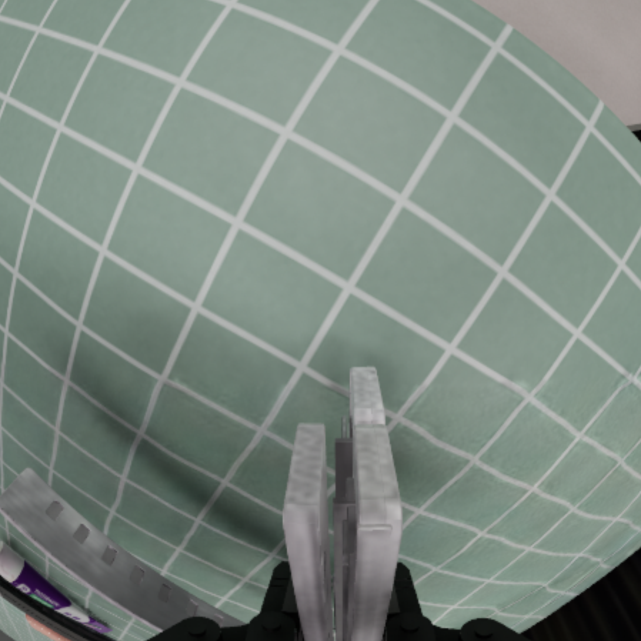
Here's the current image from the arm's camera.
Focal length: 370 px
(1) Up or down, and how much, to bring the fingers in line with the spot at column 44, row 496 in the wrist camera picture (inches)? Number only. Count up as positive.
Solution: 0.4
(2) Up or down, and how much, to bring the fingers in line with the spot at column 156, row 614 in the wrist camera picture (inches)? Number only. Count up as positive.
Solution: -1.9
(3) Up or down, and how much, to bring the fingers in line with the spot at column 174, row 604 in the wrist camera picture (inches)? Number only. Positive means up.
Solution: -2.0
(4) For the next grasp on the spot at column 44, row 496, shift left or shift right?
Solution: left
(5) Determine if the end effector, advanced 2 inches along its pointing direction, would still be short of the spot at column 174, row 604. Return a boolean.
Solution: False
